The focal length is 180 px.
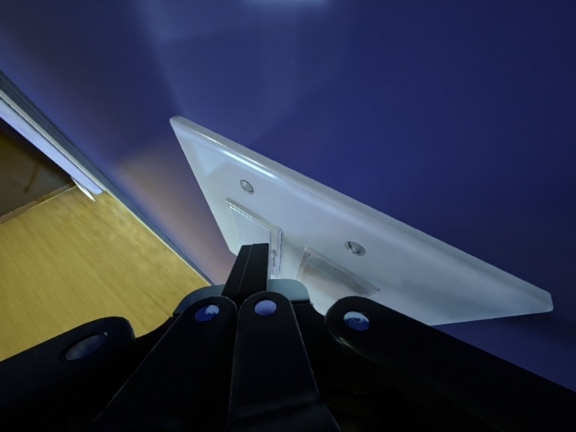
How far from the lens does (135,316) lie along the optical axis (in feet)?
3.575

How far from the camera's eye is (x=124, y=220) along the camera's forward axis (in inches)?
58.77

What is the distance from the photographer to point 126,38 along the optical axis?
0.201 feet

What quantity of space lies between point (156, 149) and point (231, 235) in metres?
0.073

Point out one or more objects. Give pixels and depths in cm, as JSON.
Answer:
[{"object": "switch plate", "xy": [238, 178], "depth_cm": 7.2}]

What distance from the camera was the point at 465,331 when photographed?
6.8 centimetres

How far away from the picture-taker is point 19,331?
1.024 metres

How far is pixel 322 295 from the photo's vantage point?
10.0 centimetres

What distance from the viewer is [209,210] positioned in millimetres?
140

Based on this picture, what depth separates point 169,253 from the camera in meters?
1.338

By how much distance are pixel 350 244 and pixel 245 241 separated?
0.068 meters

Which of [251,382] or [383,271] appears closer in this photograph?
[251,382]

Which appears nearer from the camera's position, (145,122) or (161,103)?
(161,103)

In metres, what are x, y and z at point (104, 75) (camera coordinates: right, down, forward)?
(-0.088, -0.067, 0.087)

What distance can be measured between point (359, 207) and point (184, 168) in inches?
4.16

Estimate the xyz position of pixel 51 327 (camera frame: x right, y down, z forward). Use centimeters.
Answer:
(-135.8, 63.9, 104.2)

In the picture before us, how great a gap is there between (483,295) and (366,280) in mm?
32

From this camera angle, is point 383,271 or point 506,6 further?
point 383,271
